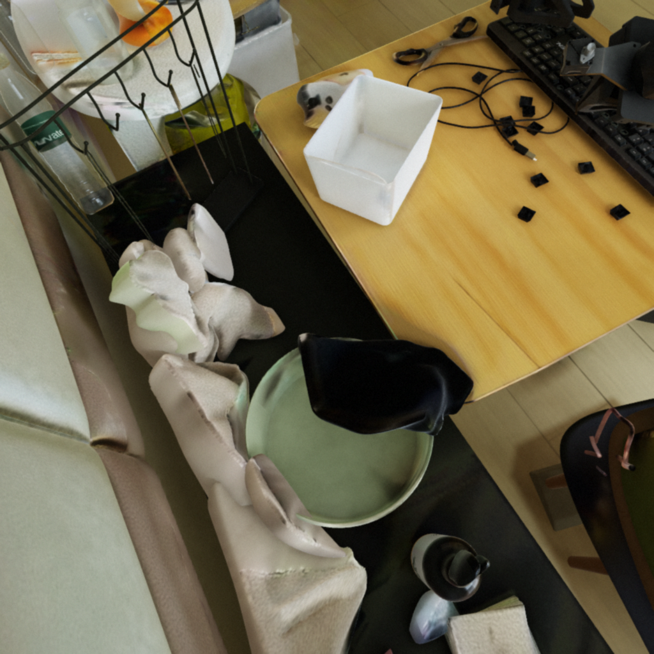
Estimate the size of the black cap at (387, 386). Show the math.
True size ~ 18.8 cm
Endpoints: (305, 381), (470, 393)
Size in pixels = sqrt((470 - 305)**2 + (393 - 381)**2) = 165 px
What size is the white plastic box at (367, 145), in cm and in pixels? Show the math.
True size ~ 17.4 cm
Endpoints: (342, 208), (394, 83)
Size in pixels = sqrt((394 - 342)**2 + (208 - 83)**2) = 135 px
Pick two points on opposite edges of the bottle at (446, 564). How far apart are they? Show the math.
True size ~ 5.2 cm
Endpoints: (428, 587), (466, 542)
Size in pixels = sqrt((466 - 428)**2 + (587 - 542)**2) = 59 px
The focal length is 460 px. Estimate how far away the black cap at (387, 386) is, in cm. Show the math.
Depth = focal length * true size / size in pixels = 460 * 18.8 / 165 = 52.4 cm
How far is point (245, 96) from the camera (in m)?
1.14
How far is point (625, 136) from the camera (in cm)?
63.3
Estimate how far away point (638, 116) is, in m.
0.48
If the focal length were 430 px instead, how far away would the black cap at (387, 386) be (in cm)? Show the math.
Depth = focal length * true size / size in pixels = 430 * 18.8 / 165 = 49.0 cm
